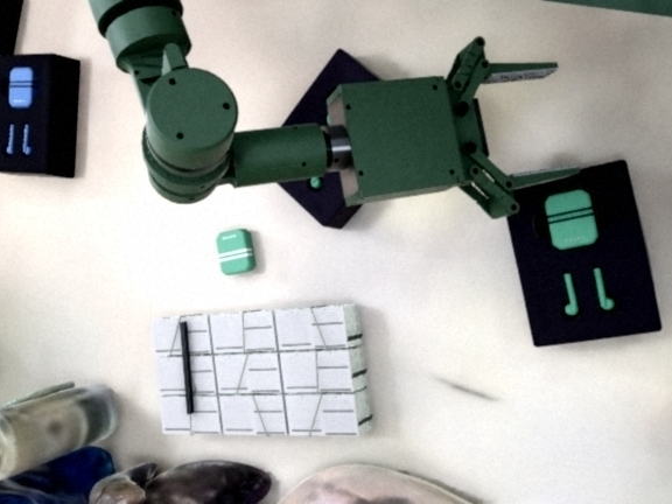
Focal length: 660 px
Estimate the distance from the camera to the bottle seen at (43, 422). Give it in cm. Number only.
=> 79.6
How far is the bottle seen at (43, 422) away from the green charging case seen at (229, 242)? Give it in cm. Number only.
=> 31.0
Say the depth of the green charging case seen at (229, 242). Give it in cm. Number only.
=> 81.7
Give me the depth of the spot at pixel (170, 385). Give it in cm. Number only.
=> 82.5
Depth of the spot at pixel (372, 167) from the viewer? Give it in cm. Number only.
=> 52.5
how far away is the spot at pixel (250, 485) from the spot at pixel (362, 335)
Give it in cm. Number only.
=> 23.3
